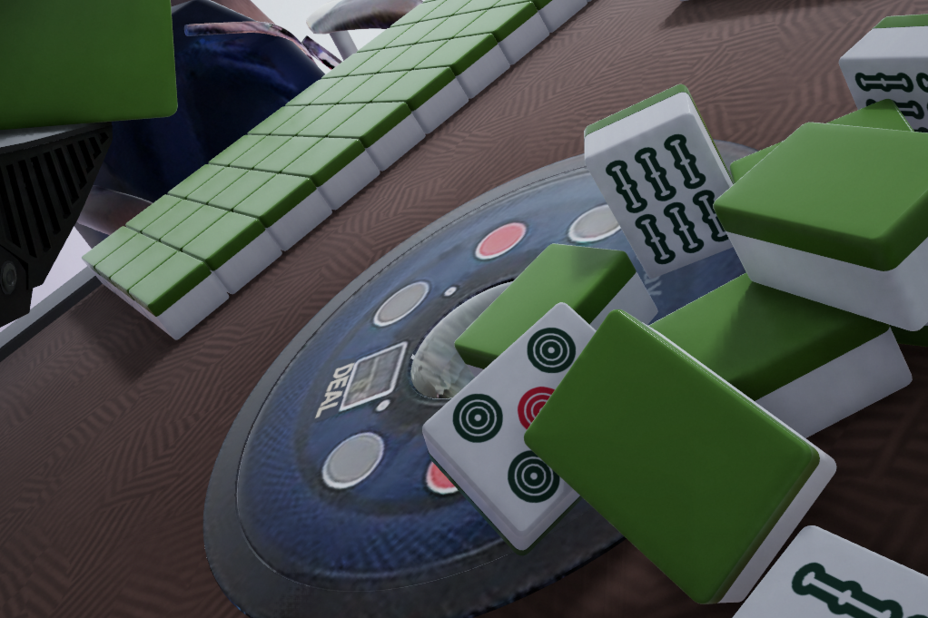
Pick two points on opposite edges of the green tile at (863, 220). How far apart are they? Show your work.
Physical span ≈ 4.4 cm
Opposite edges: (855, 313), (873, 127)
Span in the image = √((873 − 855)² + (313 − 127)²) = 187 px
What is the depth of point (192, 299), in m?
0.492
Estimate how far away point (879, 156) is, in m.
0.207
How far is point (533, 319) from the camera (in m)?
0.276
